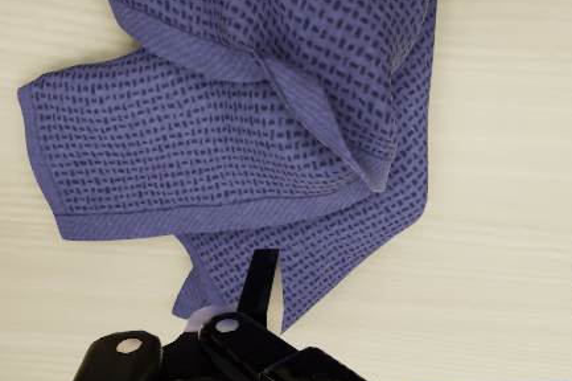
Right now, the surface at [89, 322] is 217 millimetres from the gripper tips.
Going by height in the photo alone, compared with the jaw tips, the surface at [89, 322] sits lower.
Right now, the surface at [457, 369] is 185 millimetres from the gripper tips.
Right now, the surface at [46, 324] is 235 millimetres from the gripper tips.
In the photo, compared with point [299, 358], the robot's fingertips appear higher.
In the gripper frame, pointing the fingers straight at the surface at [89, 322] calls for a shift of 162 millimetres to the left and 92 millimetres down.
